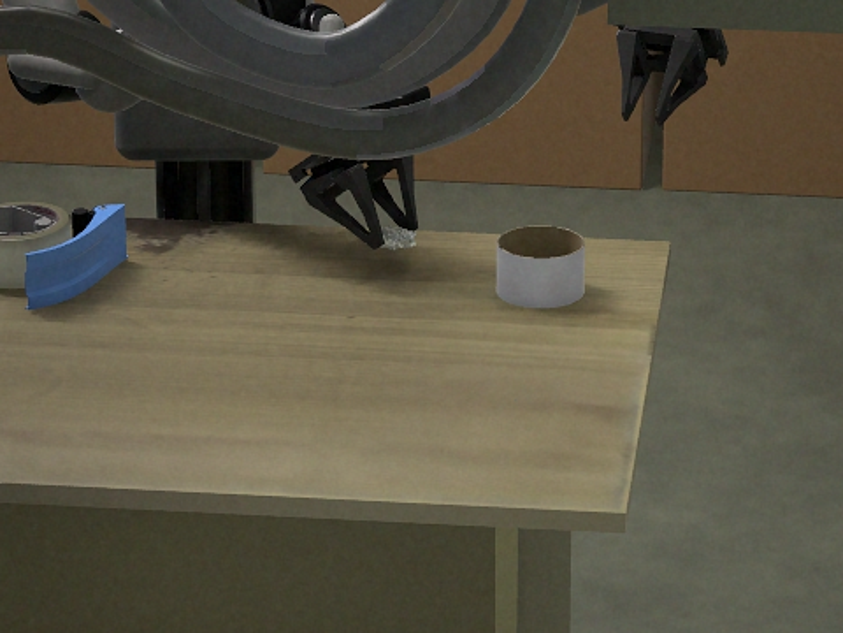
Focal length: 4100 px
* **width of the white cardboard tape core in scene:** 0.08 m
* **depth of the white cardboard tape core:** 3.66 m
